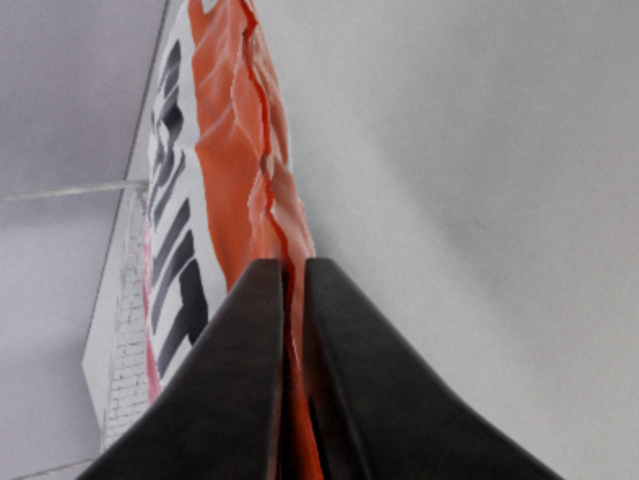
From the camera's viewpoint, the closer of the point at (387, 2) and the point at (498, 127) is the point at (498, 127).
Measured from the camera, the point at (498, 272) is 27.7 cm away.
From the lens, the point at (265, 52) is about 14.5 cm away.
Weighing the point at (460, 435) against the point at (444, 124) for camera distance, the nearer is the point at (460, 435).
